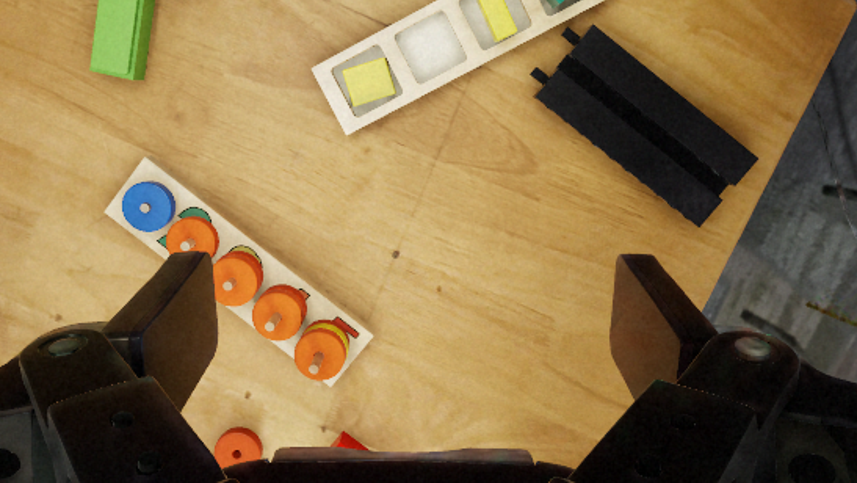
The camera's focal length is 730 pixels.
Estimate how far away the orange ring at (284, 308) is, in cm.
53.7
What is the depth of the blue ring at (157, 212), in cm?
52.3
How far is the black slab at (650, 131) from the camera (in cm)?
52.6
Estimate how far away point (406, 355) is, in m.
0.56
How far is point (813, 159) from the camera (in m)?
1.38
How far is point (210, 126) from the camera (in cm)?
53.8
